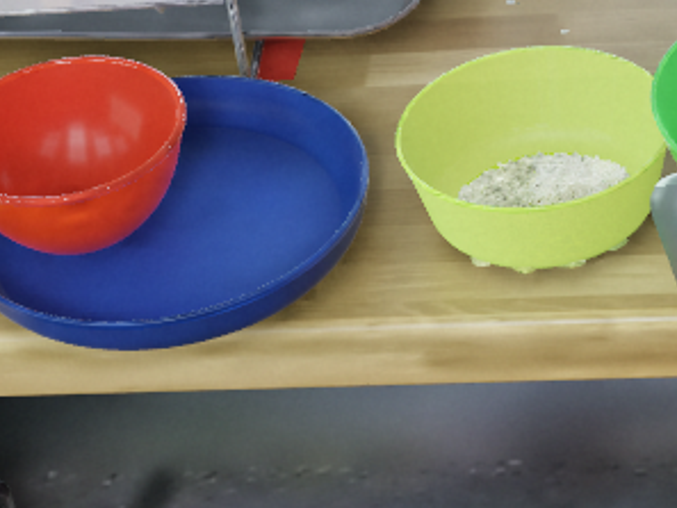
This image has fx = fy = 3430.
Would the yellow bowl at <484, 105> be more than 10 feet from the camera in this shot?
No

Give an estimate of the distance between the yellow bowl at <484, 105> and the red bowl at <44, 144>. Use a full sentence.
In the real scene, the yellow bowl at <484, 105> and the red bowl at <44, 144> are separated by 0.7 feet, point to point.

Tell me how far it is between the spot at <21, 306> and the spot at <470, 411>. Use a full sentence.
The distance separating the spot at <21, 306> and the spot at <470, 411> is roughly 3.0 feet.

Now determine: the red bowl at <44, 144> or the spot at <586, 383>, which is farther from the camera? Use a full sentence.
Of the red bowl at <44, 144> and the spot at <586, 383>, the more remote from the camera is the spot at <586, 383>.

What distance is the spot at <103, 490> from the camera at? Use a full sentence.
The estimated depth of the spot at <103, 490> from the camera is 7.7 feet.

